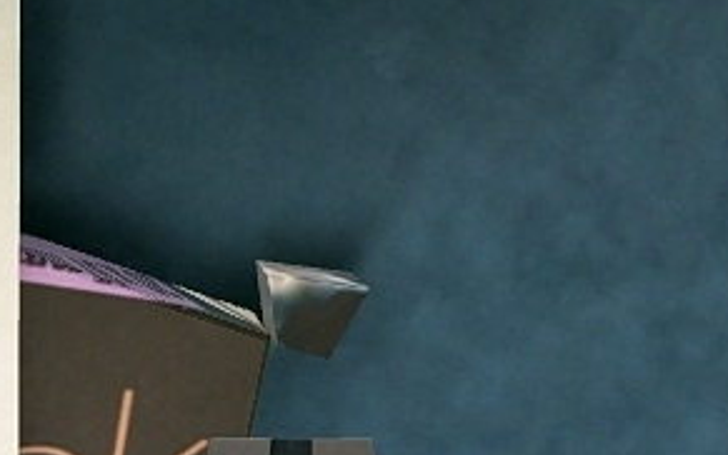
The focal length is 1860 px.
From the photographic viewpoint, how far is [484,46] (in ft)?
0.881

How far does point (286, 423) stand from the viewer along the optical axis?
27.1 cm

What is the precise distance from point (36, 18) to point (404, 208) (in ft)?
0.194

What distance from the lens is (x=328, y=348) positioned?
0.254 metres

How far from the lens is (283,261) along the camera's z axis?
0.268m

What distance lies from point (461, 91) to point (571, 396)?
0.159ft

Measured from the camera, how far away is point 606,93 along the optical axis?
273 mm

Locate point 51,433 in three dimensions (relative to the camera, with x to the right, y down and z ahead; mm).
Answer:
(-41, 27, 244)

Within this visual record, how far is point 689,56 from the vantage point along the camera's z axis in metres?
0.274

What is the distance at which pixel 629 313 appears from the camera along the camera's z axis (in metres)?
0.278

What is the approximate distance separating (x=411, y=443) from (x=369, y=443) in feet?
0.402

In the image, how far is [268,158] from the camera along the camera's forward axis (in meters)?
0.265

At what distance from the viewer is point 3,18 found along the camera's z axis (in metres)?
0.237

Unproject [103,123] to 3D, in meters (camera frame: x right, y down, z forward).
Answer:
(-0.037, -0.015, 0.260)

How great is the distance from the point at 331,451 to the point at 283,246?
11.7 cm

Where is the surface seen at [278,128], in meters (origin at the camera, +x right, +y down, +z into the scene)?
(-0.012, -0.014, 0.265)
